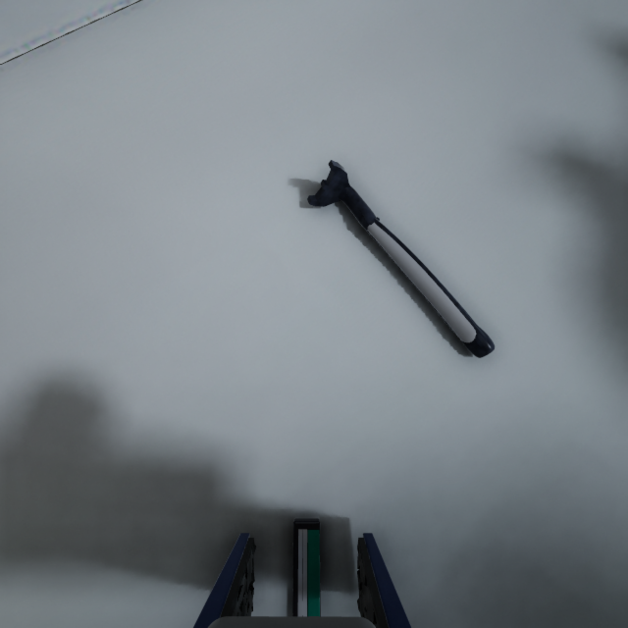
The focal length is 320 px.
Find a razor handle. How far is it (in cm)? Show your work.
Position in the image: (442, 299)
Edge pixels: (321, 181), (492, 351)
Size in pixels = sqrt((492 - 321)^2 + (351 - 181)^2) = 241 px
Real size ≈ 11.1 cm
Depth = focal length * real size / size in pixels = 320 * 11.1 / 241 = 14.7 cm
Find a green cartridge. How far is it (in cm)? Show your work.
Position in the image: (302, 602)
Edge pixels: (293, 567), (319, 567)
Size in pixels = 319 - 293 = 26 px
Real size ≈ 1.0 cm
Depth = focal length * real size / size in pixels = 320 * 1.0 / 26 = 12.3 cm
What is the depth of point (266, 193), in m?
0.168
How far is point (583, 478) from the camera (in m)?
0.137
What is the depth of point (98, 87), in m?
0.183
